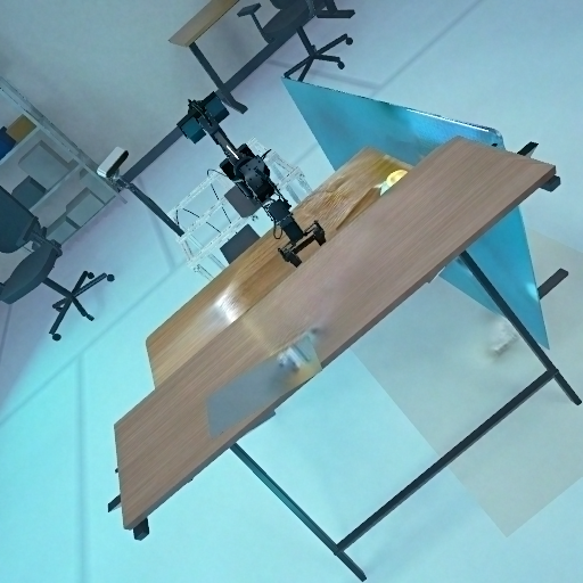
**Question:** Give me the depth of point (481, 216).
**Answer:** 572 mm

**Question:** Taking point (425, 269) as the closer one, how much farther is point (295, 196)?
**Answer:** 1134 mm

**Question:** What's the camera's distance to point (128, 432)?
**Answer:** 711 mm

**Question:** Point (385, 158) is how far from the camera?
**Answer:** 1001 mm

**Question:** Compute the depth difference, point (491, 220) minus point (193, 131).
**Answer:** -322 mm

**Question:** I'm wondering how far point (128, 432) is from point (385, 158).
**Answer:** 826 mm

